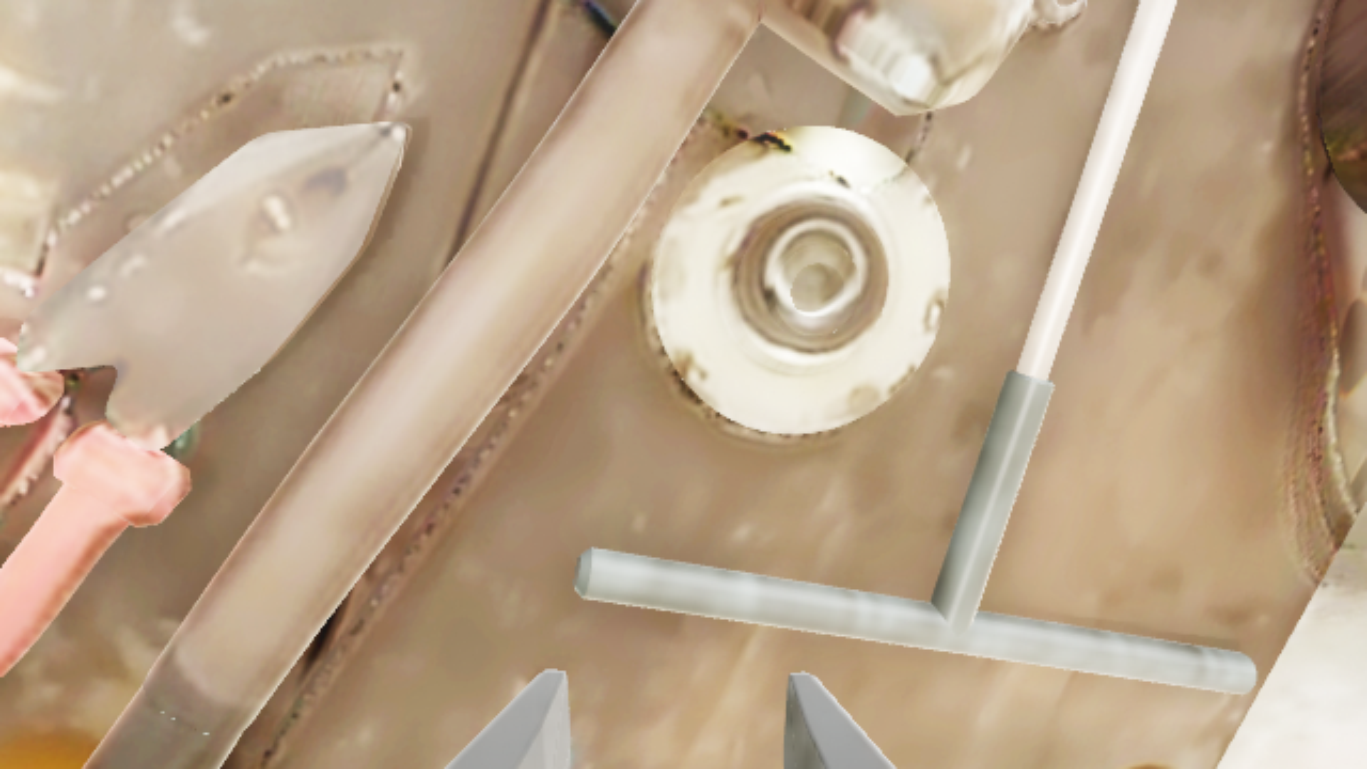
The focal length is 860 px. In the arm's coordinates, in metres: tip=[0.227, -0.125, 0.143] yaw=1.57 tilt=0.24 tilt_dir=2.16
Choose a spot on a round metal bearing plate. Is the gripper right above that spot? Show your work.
Round metal bearing plate: at (799, 257)
Where the gripper would land: (609, 490)
Offset right in the picture ≈ 0.037 m
Offset up in the picture ≈ 0.050 m
Picture right, in the arm's axes = (cos(yaw), sin(yaw)) = (cos(1.57), sin(1.57)) = (0.001, 1.000)
Picture up, in the arm's axes = (-sin(yaw), cos(yaw)) = (-1.000, 0.001)
Move = offset right · picture right + offset up · picture up = 0.037 · (0.001, 1.000) + 0.050 · (-1.000, 0.001) = (-0.050, 0.037) m
Goal = tip + move = (0.227, -0.125) + (-0.050, 0.037) = (0.177, -0.088) m
Distance to move = √((-0.050)² + 0.037²) = 0.062 m
Lined up (within 0.02 m)? 0.062 ≥ 0.02, so no
